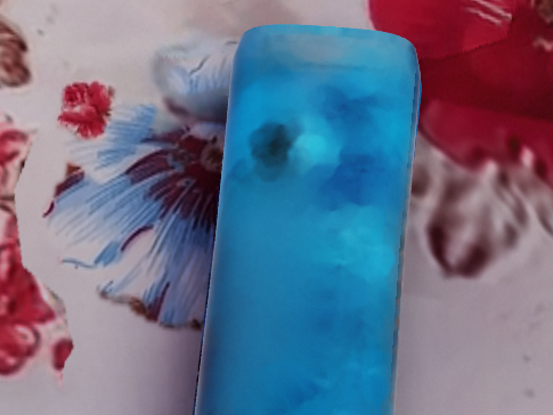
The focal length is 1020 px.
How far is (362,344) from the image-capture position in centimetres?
17.9

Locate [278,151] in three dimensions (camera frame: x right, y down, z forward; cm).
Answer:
(0.0, -1.0, 19.1)

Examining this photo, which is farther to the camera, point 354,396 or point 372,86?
point 372,86

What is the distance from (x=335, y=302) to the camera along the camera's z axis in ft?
0.59

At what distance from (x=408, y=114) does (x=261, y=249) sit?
0.04 metres

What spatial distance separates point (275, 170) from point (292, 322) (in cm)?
2.9

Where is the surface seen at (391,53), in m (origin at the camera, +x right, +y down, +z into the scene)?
(0.022, -0.030, 0.199)

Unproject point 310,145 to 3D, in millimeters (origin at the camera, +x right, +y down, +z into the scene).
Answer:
(6, -12, 191)

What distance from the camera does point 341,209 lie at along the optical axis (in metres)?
0.19

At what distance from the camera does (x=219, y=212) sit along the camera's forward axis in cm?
19.5

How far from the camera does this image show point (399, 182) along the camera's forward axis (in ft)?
0.63

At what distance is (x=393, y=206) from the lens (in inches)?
7.46

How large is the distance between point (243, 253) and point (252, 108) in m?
0.03

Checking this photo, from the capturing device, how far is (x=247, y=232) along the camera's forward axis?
18.6 cm

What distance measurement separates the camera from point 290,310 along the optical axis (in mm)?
180

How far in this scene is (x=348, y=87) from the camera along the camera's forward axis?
0.641 feet

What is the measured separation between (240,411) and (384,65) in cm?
7.2
